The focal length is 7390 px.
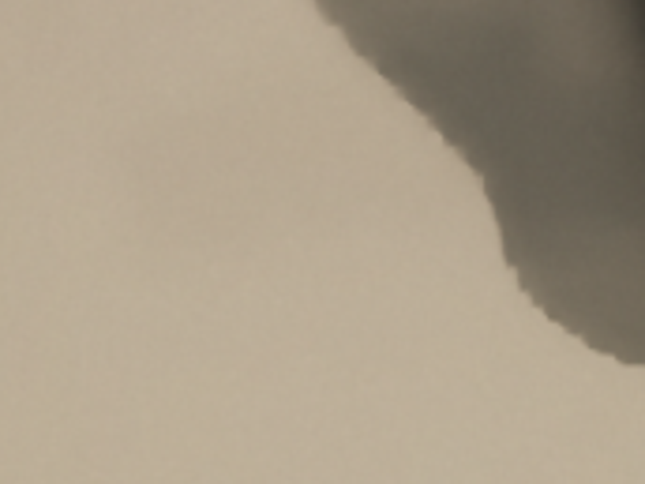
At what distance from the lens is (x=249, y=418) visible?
0.758 metres

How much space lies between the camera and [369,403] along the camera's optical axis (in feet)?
2.485

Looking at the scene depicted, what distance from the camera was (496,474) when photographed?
75.4cm

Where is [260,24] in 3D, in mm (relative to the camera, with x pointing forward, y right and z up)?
(772, -6, 23)

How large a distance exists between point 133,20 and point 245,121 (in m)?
0.017

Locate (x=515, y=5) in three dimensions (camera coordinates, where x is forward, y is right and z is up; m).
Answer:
(0.772, 0.020, 0.025)

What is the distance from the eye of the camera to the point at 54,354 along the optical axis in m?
0.761

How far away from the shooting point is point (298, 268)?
2.503 feet

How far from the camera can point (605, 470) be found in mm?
754

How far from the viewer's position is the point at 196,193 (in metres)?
0.766

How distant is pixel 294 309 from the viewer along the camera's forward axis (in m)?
0.761

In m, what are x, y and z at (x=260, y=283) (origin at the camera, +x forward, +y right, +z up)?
(0.763, -0.006, -0.004)

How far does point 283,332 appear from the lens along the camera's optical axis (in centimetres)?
76.1
